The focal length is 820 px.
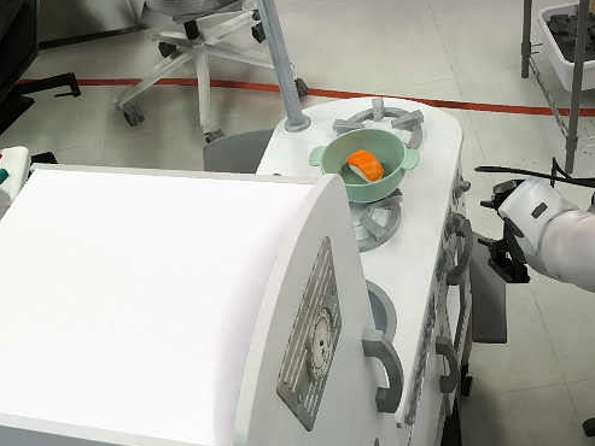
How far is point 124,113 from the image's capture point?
283.6cm

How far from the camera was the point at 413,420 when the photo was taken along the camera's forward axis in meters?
1.002

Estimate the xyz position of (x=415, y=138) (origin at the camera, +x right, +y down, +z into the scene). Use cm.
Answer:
(17.7, -12.8, 123.8)

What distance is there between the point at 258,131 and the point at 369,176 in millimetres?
424

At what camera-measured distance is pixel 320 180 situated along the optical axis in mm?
625

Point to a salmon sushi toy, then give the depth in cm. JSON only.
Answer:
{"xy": [372, 174], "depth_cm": 113.8}

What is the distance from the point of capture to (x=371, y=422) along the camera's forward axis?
0.802 metres

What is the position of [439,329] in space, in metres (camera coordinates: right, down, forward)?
(0.203, 0.152, 1.173)

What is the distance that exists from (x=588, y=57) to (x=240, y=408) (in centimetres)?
218.1

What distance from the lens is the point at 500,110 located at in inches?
102.49

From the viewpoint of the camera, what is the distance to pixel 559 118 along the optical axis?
2377 millimetres

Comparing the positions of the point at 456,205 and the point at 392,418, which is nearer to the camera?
the point at 392,418

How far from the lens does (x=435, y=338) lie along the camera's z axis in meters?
1.134

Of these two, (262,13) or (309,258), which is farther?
(262,13)

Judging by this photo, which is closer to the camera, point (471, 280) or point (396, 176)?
point (396, 176)

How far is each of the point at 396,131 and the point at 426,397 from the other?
0.401 meters

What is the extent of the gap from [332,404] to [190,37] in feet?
7.599

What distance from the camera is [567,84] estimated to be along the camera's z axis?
2.412m
